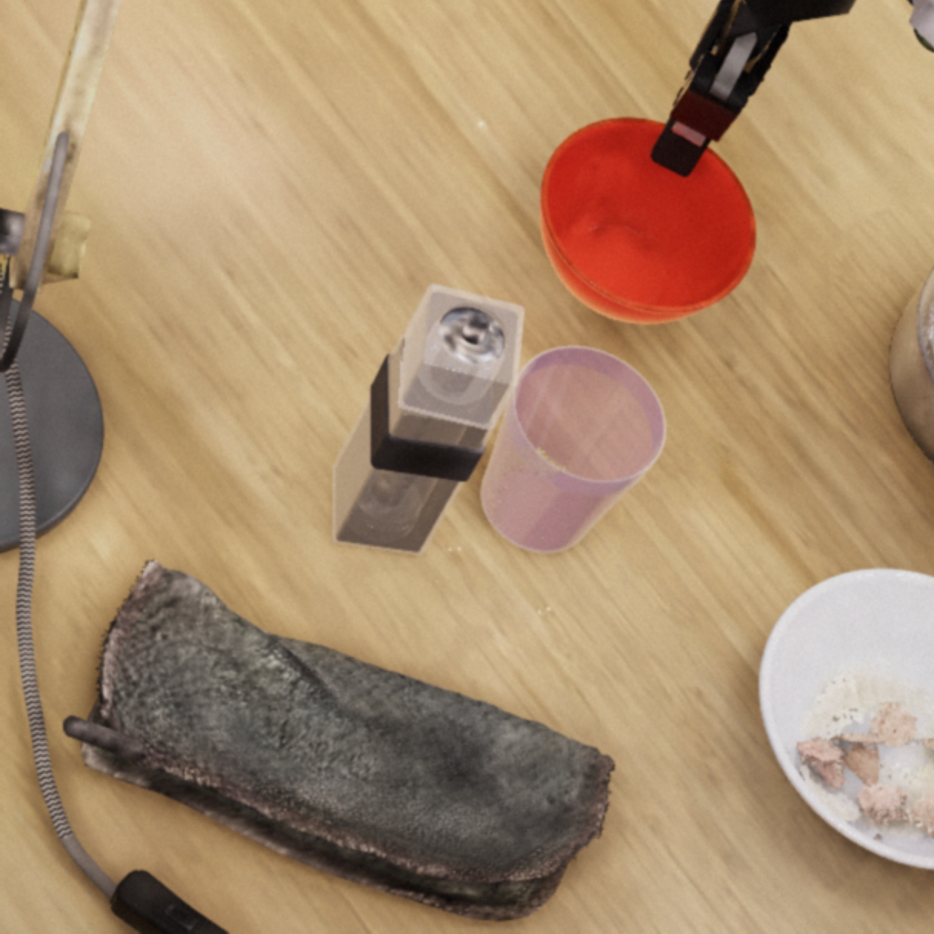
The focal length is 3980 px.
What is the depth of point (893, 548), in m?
1.961
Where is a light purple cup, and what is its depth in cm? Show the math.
Pixel: (605, 393)
Endpoints: (488, 517), (635, 370)
Span in the image = sqrt((635 - 488)^2 + (517 - 370)^2) = 208 px
Actual span ≈ 10.0 cm
Depth = focal length * actual span / span in the image = 3980 * 10.0 / 208 = 191.3 cm
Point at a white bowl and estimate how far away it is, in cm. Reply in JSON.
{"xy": [845, 634], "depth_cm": 189.4}
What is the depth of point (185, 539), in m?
1.830
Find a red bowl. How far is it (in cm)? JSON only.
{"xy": [657, 260], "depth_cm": 196.9}
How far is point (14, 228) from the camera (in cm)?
159.3
